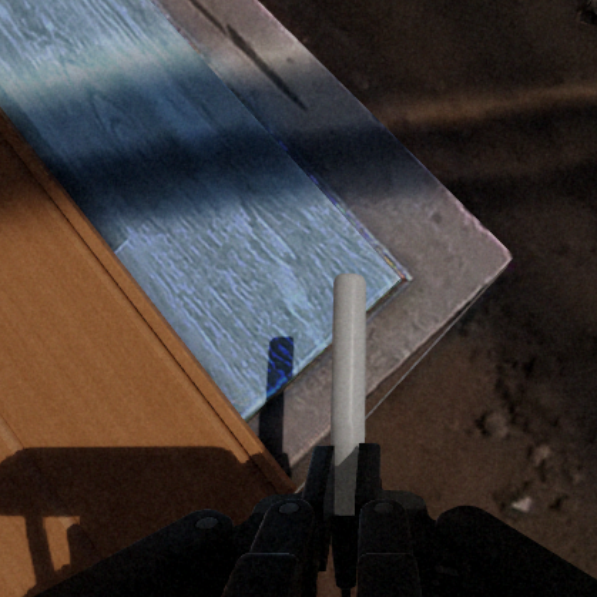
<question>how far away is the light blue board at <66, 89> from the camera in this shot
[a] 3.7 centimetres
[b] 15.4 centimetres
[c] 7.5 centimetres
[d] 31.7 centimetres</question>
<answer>d</answer>
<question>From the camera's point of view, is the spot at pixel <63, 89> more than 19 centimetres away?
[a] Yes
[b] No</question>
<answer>a</answer>
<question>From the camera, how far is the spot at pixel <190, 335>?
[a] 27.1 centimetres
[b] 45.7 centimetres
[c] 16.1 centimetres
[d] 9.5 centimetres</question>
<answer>a</answer>
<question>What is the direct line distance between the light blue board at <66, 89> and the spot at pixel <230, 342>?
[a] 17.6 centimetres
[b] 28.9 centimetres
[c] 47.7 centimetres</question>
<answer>a</answer>
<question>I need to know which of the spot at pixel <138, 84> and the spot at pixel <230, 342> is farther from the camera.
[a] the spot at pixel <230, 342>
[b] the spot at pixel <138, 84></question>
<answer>b</answer>
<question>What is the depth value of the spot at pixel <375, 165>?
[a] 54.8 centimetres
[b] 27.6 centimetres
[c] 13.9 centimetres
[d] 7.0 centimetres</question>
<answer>b</answer>
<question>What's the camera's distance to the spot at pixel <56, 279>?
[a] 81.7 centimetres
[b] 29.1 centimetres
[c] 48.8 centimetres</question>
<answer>b</answer>
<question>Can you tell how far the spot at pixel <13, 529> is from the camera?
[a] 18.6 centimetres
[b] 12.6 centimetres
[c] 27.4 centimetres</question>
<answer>c</answer>
